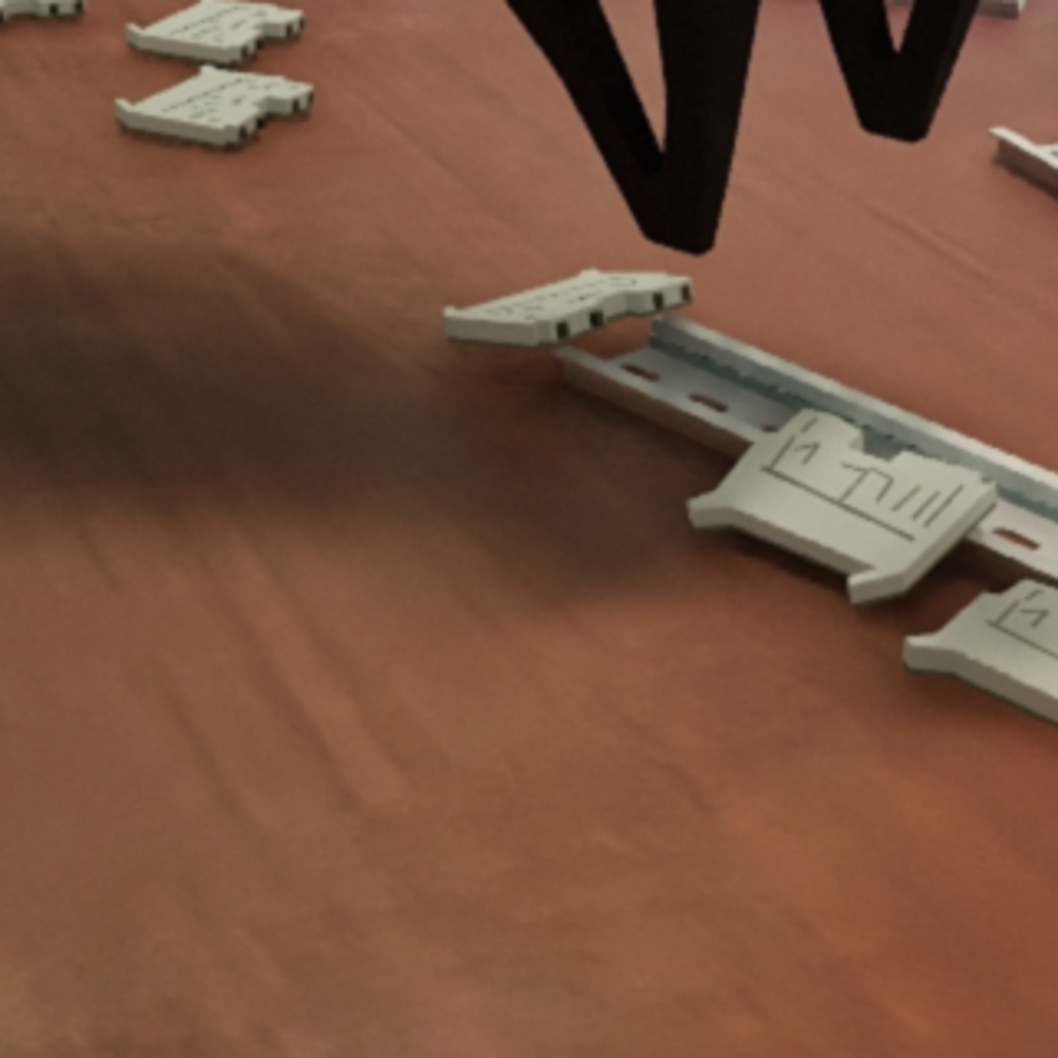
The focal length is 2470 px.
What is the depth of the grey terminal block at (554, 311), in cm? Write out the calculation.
Actual span ≈ 5.4 cm
Opposite edges: (448, 340), (691, 276)
Span in the image = √((691 − 448)² + (340 − 276)²) = 251 px
Depth = focal length × actual span / span in the image = 2470 × 5.4 / 251 = 53.1 cm
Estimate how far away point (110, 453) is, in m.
0.471
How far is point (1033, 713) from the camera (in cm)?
40.3
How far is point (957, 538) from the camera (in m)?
0.441
